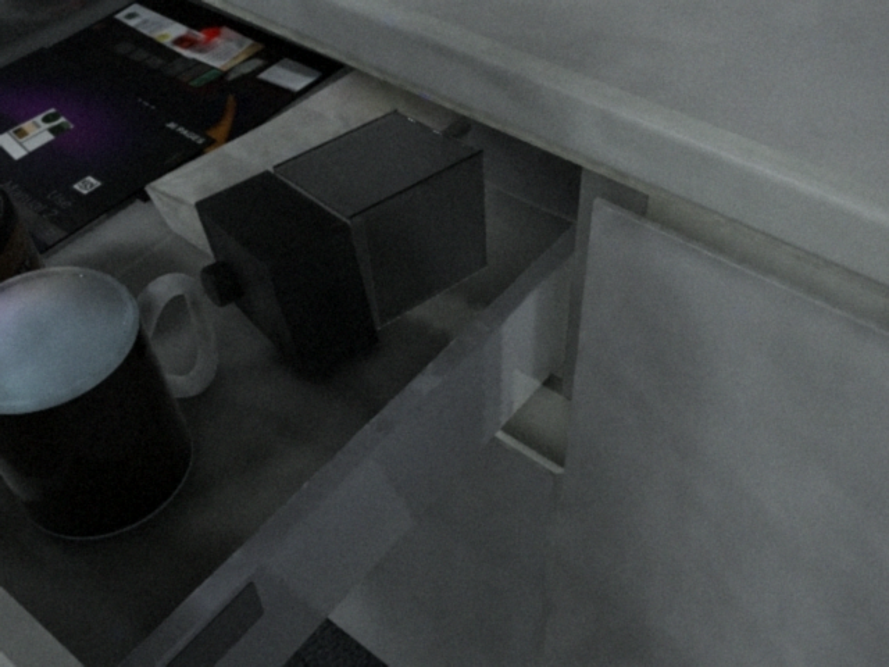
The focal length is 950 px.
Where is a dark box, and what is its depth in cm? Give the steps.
Location: (441, 202)
Endpoints: (358, 126), (450, 287)
Apparent size = √((450 − 358)² + (287 − 126)²) = 185 px
Physical size ≈ 10.9 cm
Depth = focal length × physical size ÷ apparent size = 950 × 10.9 ÷ 185 = 56.0 cm
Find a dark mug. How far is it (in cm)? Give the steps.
Location: (109, 473)
Endpoints: (109, 275), (109, 536)
Apparent size = 536 − 275 = 261 px
Physical size ≈ 12.6 cm
Depth = focal length × physical size ÷ apparent size = 950 × 12.6 ÷ 261 = 45.9 cm
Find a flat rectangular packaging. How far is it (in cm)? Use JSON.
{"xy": [153, 39], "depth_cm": 77.2}
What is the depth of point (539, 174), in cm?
56.5
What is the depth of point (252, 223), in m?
0.499
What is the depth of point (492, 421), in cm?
50.6
